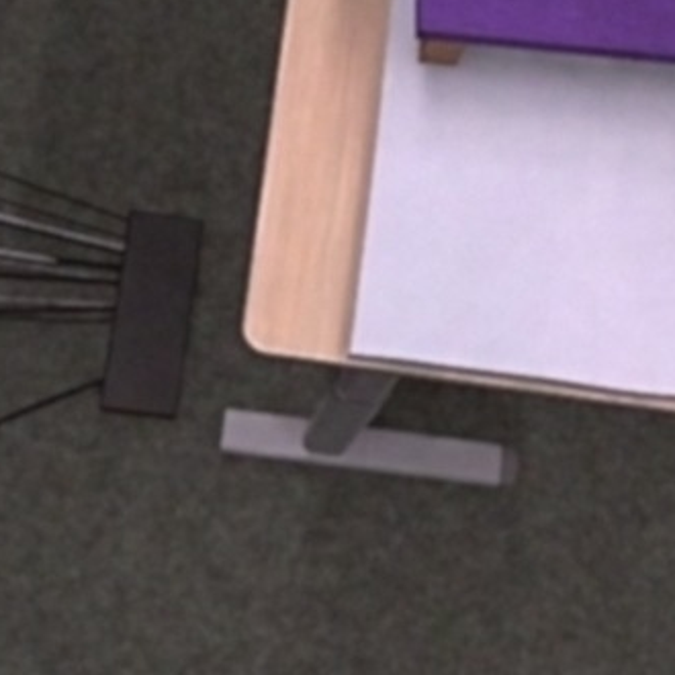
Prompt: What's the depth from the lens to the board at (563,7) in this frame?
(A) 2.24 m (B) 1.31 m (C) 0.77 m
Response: (B)

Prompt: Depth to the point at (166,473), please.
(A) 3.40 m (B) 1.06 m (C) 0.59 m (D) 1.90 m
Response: (D)

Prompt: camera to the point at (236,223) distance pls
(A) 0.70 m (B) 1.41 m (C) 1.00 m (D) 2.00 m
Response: (D)

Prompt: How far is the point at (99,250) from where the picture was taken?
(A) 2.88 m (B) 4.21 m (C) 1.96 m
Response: (C)

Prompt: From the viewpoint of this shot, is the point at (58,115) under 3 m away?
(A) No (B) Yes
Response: (B)

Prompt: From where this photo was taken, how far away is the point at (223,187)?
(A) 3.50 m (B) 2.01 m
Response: (B)

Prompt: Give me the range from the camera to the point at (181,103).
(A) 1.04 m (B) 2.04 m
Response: (B)

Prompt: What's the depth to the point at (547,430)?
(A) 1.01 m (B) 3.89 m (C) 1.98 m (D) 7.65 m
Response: (C)

